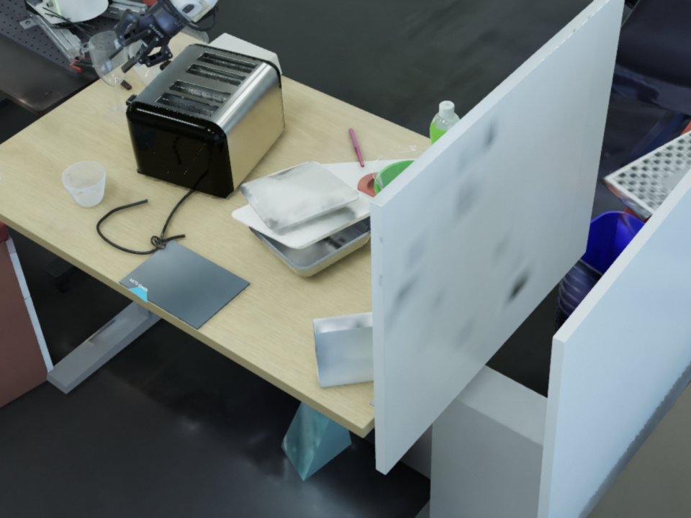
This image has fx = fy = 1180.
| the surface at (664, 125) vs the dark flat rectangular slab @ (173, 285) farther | The surface at (664, 125). |
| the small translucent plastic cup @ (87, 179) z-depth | 253 cm. |
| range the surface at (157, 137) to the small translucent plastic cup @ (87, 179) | 20 cm. |
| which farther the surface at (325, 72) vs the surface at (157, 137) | The surface at (325, 72). |
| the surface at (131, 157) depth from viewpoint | 262 cm. |
